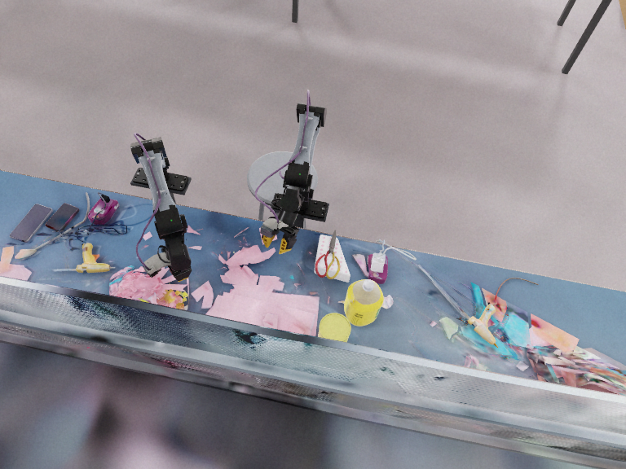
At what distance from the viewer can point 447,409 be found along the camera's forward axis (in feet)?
3.782

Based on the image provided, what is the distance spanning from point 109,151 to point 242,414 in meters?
2.064

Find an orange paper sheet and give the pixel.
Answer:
[566,339]

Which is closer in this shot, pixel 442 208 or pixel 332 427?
pixel 332 427

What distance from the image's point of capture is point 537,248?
2649 mm

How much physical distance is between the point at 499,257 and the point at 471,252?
0.495ft

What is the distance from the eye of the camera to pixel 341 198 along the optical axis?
276.7 centimetres

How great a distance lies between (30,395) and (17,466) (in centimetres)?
18.6

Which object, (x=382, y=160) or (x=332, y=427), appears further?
(x=382, y=160)

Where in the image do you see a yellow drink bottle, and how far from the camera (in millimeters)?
[367, 304], 1424 millimeters

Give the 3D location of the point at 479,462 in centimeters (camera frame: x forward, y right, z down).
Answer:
(133.9, 46.6, 63.7)

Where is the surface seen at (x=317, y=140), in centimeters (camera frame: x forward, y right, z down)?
(301.2, 2.8, -59.3)

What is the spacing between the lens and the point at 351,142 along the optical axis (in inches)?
118.81

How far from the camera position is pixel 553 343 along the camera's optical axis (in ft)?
5.076

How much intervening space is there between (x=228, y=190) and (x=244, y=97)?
796 millimetres

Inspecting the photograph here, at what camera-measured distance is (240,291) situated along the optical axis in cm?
158.6

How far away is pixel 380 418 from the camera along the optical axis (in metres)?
1.365

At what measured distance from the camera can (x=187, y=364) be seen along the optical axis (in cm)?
134.1

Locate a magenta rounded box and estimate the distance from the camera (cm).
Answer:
[105, 214], 168.6 cm

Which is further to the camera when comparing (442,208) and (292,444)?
(442,208)
